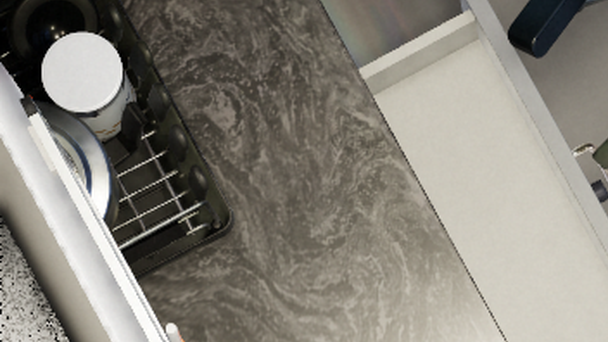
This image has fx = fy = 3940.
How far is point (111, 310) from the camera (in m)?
2.778
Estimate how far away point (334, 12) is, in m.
4.807
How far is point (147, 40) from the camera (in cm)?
394.5
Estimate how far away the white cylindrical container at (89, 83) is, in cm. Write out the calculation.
Physical size ≈ 7.1 cm
Endpoints: (68, 110), (115, 51)
Size in pixels = √((115 − 68)² + (110 − 51)²) = 75 px
Depth = focal length × physical size / size in pixels = 3940 × 7.1 / 75 = 373.0 cm
